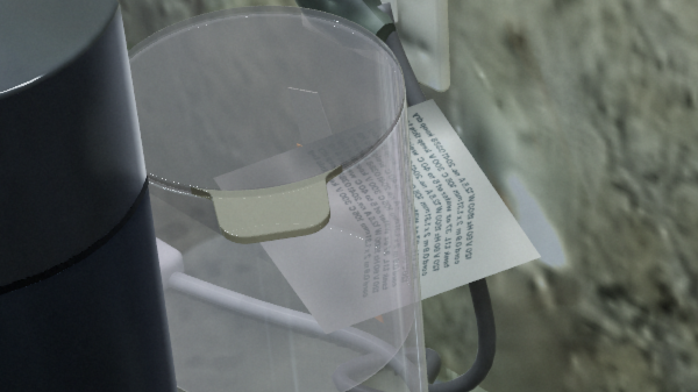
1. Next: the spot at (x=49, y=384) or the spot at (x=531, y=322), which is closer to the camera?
Checking the spot at (x=49, y=384) against the spot at (x=531, y=322), the one with less depth is the spot at (x=49, y=384).
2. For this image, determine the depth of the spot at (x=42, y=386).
The distance between the camera and the spot at (x=42, y=386) comes out to 24 inches.
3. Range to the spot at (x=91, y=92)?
The z-distance from the camera to the spot at (x=91, y=92) is 23 inches.
